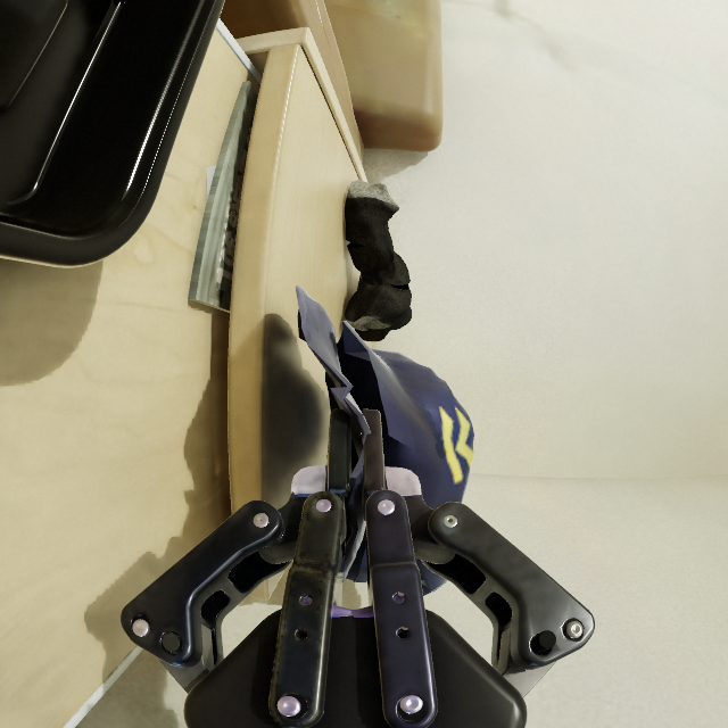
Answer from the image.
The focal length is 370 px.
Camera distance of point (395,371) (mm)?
224 mm.

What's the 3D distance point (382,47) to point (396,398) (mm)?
728 mm.

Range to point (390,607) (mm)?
74 mm.

